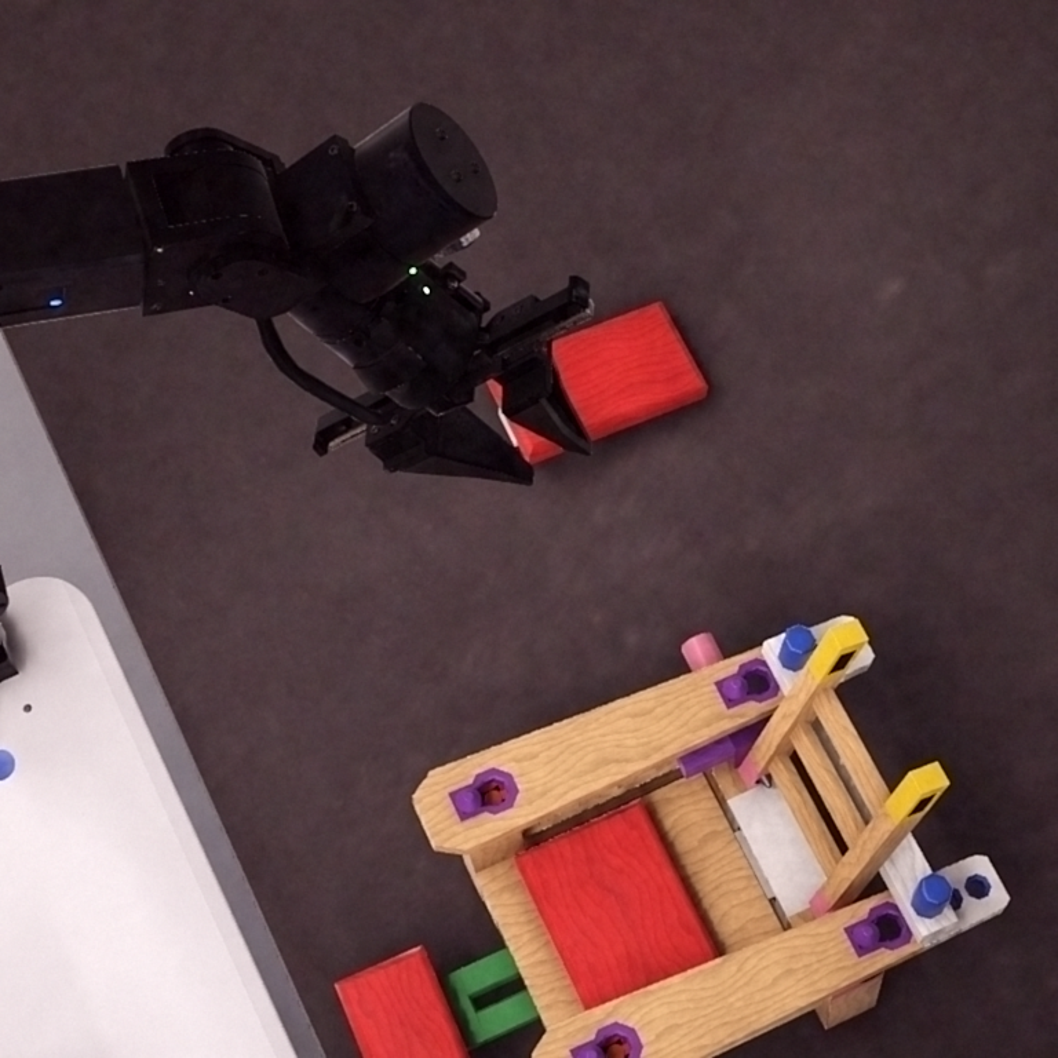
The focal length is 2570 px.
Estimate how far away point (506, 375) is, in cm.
125.0
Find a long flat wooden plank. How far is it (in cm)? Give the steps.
Location: (599, 765)
Edges: (423, 824), (771, 669)
Size in the image = sqrt((771 - 423)**2 + (824 - 669)**2) = 381 px
Physical size ~ 20.1 cm
Depth = focal length * physical size / size in the image = 2570 * 20.1 / 381 = 135.6 cm
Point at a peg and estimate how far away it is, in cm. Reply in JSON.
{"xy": [802, 648], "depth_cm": 129.7}
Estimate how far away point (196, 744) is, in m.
1.463
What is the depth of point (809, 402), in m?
1.523
